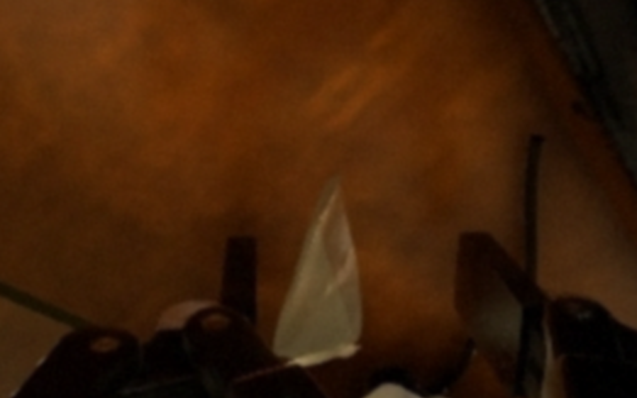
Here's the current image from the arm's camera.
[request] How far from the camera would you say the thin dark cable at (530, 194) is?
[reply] About 174 mm from the camera.
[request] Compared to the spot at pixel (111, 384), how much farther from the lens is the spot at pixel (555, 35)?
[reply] 22 mm more distance.
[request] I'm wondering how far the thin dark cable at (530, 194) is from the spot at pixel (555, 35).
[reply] They're about 54 mm apart.
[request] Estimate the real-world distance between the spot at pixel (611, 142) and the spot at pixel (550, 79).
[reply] Around 18 mm, point to point.
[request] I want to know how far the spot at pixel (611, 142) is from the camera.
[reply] Close to 146 mm.
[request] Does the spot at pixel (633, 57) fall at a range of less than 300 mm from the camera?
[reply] Yep.
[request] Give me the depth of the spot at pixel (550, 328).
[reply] Close to 124 mm.
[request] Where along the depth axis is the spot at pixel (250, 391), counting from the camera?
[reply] It's 96 mm away.
